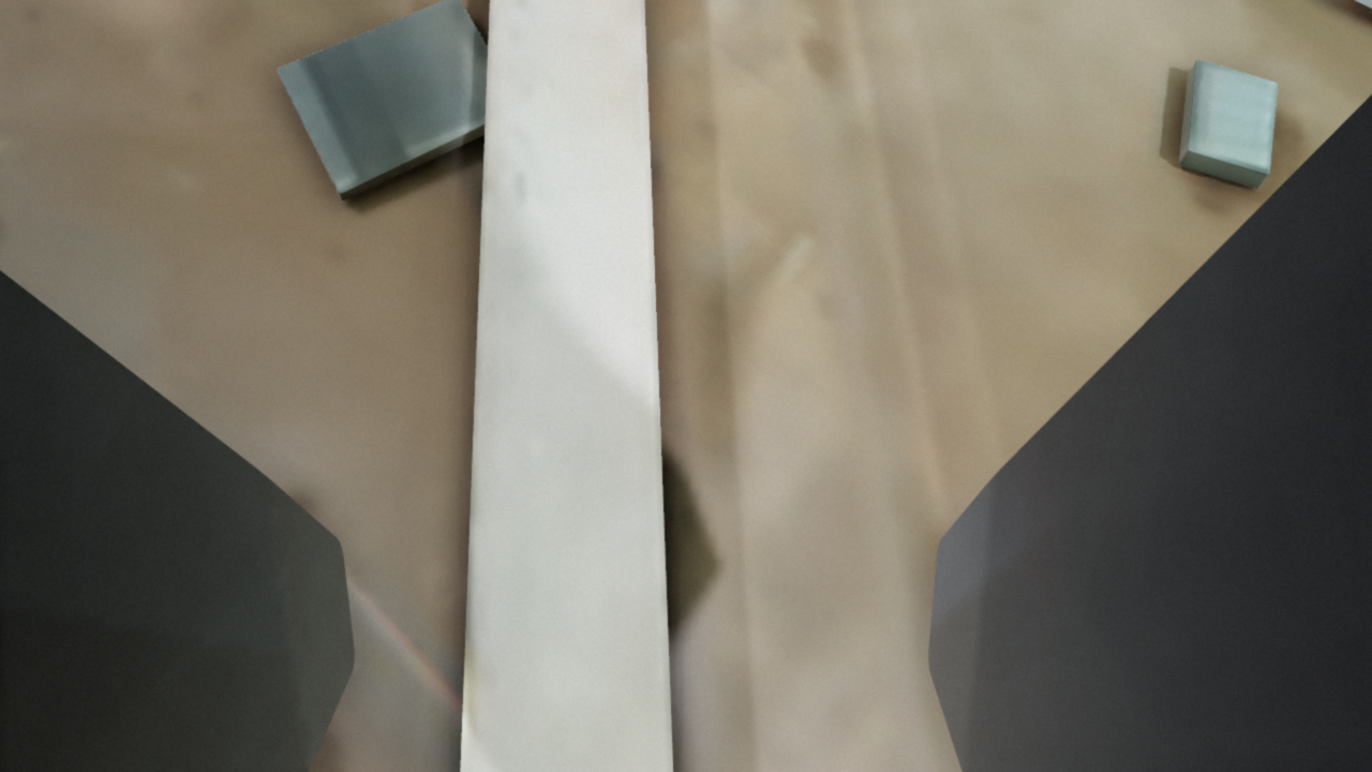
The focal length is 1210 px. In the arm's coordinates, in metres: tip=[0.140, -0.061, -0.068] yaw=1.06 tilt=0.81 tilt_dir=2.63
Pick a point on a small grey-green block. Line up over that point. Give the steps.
Small grey-green block: pixel (1239, 145)
Where the gripper would land: (650, 670)
Gap right in the image ~ 0.075 m
Gap up in the image ~ 0.068 m
Image right, in the arm's axes = (cos(yaw), sin(yaw)) = (cos(1.06), sin(1.06)) = (0.489, 0.872)
Image up, in the arm's axes = (-sin(yaw), cos(yaw)) = (-0.872, 0.489)
Move = gap right * image right + gap up * image up = 0.075 * (0.489, 0.872) + 0.068 * (-0.872, 0.489) = (-0.023, 0.099) m
New position = tip + move = (0.140, -0.061) + (-0.023, 0.099) = (0.117, 0.038) m
Length of the move = sqrt((-0.023)**2 + 0.099**2) = 0.102 m
Lined up before the move (within 0.02 m)? 0.102 >= 0.02, so no
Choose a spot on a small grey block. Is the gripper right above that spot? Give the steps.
Small grey block: pixel (427, 59)
Where the gripper would land: (650, 670)
Gap right in the image ~ -0.031 m
Gap up in the image ~ 0.084 m
Image right, in the arm's axes = (cos(yaw), sin(yaw)) = (cos(1.06), sin(1.06)) = (0.489, 0.872)
Image up, in the arm's axes = (-sin(yaw), cos(yaw)) = (-0.872, 0.489)
Move = gap right * image right + gap up * image up = -0.031 * (0.489, 0.872) + 0.084 * (-0.872, 0.489) = (-0.088, 0.014) m
New position = tip + move = (0.140, -0.061) + (-0.088, 0.014) = (0.052, -0.047) m
Length of the move = sqrt((-0.088)**2 + 0.014**2) = 0.089 m
Lined up (within 0.02 m)? 0.089 >= 0.02, so no
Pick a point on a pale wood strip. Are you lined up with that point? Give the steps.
Pale wood strip: pixel (596, 555)
Where the gripper would land: (650, 670)
Gap right in the image ~ -0.006 m
Gap up in the image ~ 0.013 m
Image right, in the arm's axes = (cos(yaw), sin(yaw)) = (cos(1.06), sin(1.06)) = (0.489, 0.872)
Image up, in the arm's axes = (-sin(yaw), cos(yaw)) = (-0.872, 0.489)
Move = gap right * image right + gap up * image up = -0.006 * (0.489, 0.872) + 0.013 * (-0.872, 0.489) = (-0.014, 0.001) m
New position = tip + move = (0.140, -0.061) + (-0.014, 0.001) = (0.126, -0.060) m
Length of the move = sqrt((-0.014)**2 + 0.001**2) = 0.014 m
Lined up (within 0.02 m)? 0.014 < 0.02, so yes
